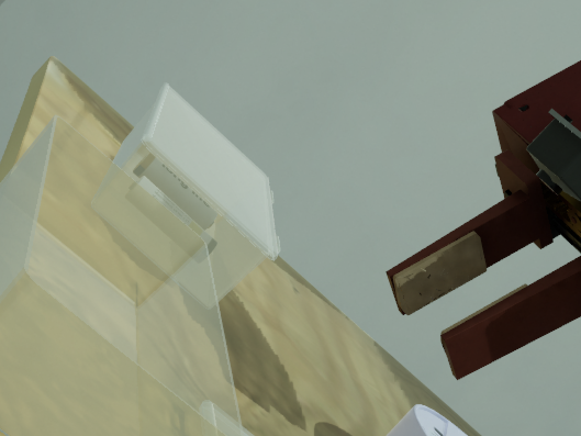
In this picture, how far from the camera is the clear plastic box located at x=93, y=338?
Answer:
34.4 cm
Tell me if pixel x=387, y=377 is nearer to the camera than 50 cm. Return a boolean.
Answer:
False
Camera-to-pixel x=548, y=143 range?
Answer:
52.1 cm
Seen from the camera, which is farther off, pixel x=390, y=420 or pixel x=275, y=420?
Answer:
Pixel x=390, y=420
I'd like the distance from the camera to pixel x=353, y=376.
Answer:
74.4 cm
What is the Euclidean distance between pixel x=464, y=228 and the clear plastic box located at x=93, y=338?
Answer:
24.3 cm
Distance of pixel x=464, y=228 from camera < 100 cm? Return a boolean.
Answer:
True
